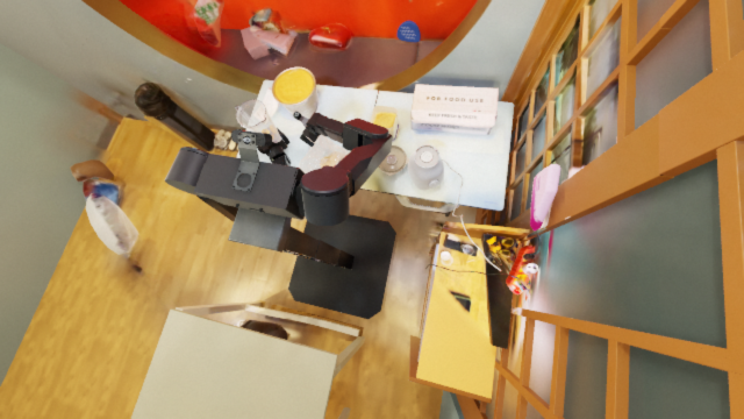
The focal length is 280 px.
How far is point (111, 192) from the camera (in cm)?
235.8
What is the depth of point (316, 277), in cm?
179.2
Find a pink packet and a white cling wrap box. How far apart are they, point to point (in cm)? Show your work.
Pink packet: pixel (262, 48), depth ~ 219.2 cm
White cling wrap box: pixel (436, 105), depth ~ 117.2 cm
Gap in the image plane ~ 138.5 cm
Depth gap = 219.2 - 117.2 = 102.0 cm
Distance = sqrt(gap in the image plane**2 + depth gap**2) = sqrt(138.5**2 + 102.0**2) = 172.0 cm
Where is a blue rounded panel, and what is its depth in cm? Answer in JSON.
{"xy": [410, 30], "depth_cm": 197.7}
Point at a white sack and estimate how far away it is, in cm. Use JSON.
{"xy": [105, 228], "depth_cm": 209.5}
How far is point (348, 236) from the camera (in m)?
1.833
